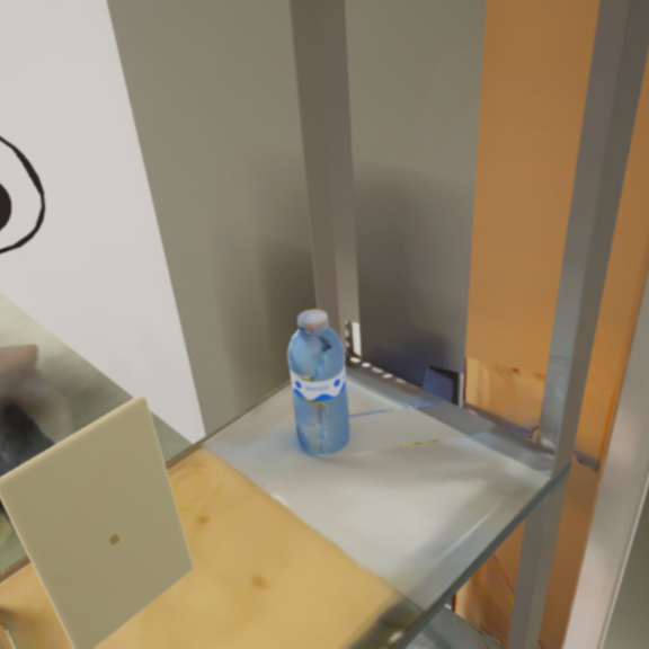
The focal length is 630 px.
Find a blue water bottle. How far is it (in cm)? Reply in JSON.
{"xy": [326, 400], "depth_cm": 64.4}
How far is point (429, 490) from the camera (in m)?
0.626
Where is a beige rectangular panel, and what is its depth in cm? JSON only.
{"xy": [108, 519], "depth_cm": 25.7}
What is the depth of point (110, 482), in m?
0.251
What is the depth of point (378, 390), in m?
0.767
